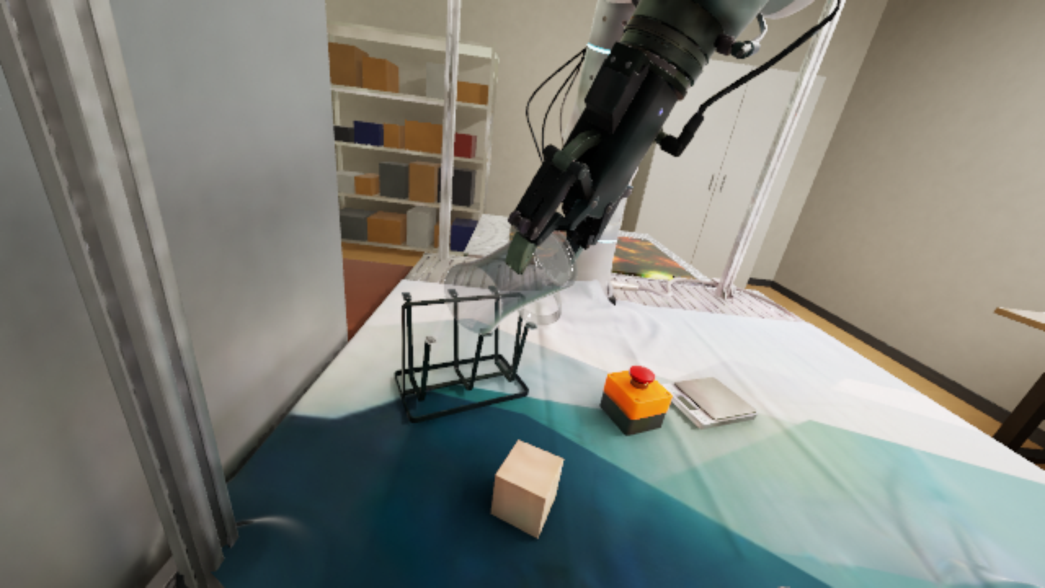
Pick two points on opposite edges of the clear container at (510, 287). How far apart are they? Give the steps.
Physical size: about 14.4 cm
Opposite edges: (447, 303), (577, 271)
Size in the image = sqrt((577 - 447)^2 + (303 - 271)^2) = 134 px
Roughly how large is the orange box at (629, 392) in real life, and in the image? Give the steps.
Physical size: about 11.0 cm
Opposite edges: (612, 372), (659, 427)
Size in the image = sqrt((659 - 612)^2 + (427 - 372)^2) = 72 px
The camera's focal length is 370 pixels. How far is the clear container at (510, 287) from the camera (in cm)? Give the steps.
Depth = focal length * physical size / size in the image = 370 * 14.4 / 134 = 39.8 cm
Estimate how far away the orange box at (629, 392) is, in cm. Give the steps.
Depth = focal length * physical size / size in the image = 370 * 11.0 / 72 = 56.5 cm
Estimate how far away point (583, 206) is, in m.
0.313
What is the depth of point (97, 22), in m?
0.179
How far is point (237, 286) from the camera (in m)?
0.431
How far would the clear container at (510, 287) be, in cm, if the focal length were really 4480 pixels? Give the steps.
Depth = focal length * physical size / size in the image = 4480 * 14.4 / 134 = 481.4 cm
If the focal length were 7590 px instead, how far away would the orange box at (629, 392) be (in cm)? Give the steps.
Depth = focal length * physical size / size in the image = 7590 * 11.0 / 72 = 1159.6 cm
